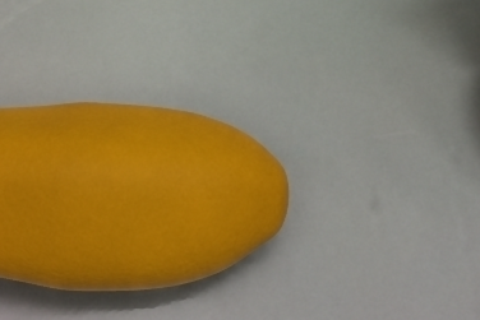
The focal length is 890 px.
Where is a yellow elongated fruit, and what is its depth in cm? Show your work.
Location: (110, 199)
Opposite edges: (109, 103), (109, 290)
Apparent span = 290 − 103 = 187 px
True span ≈ 5.5 cm
Distance = focal length × true span / apparent span = 890 × 5.5 / 187 = 26.2 cm
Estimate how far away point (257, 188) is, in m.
0.267
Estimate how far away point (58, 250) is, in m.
0.247
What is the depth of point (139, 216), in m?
0.249
